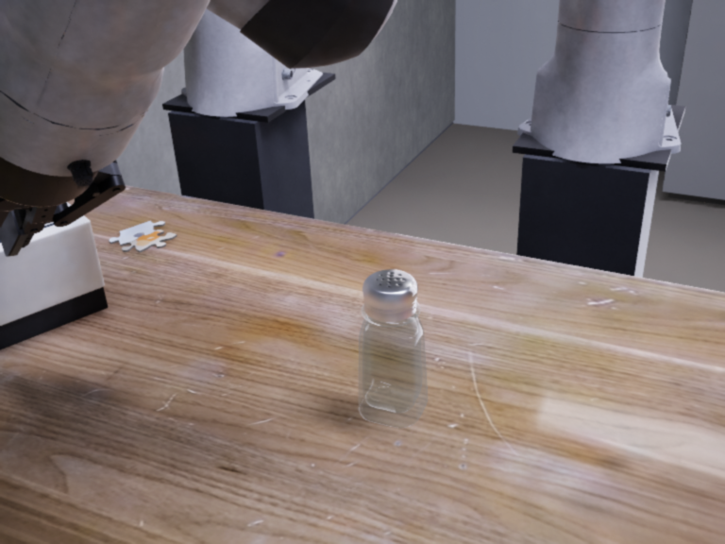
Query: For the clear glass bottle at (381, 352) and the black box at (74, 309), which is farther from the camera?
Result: black box
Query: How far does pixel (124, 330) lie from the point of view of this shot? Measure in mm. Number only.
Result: 646
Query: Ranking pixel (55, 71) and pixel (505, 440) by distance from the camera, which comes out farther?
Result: pixel (505, 440)
